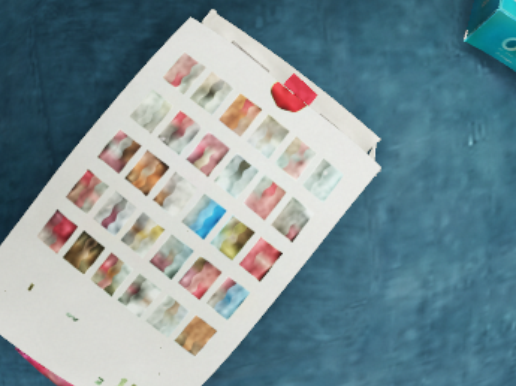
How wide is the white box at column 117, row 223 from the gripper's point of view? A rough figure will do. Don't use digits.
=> nine centimetres
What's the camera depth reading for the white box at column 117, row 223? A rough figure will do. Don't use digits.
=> sixteen centimetres
